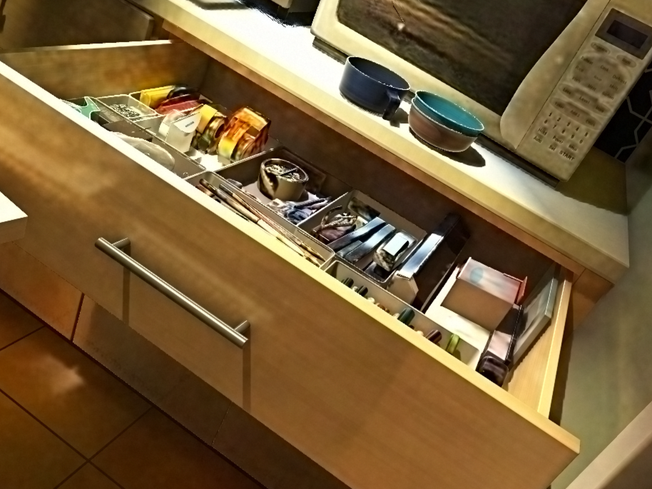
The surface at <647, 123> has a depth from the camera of 1.305 metres.
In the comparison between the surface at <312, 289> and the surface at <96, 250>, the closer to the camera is the surface at <312, 289>.
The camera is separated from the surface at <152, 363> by 1.280 metres.
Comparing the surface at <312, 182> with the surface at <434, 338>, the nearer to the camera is the surface at <434, 338>.
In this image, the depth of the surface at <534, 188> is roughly 0.927 metres.
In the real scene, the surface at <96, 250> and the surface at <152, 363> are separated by 0.658 metres, point to point.
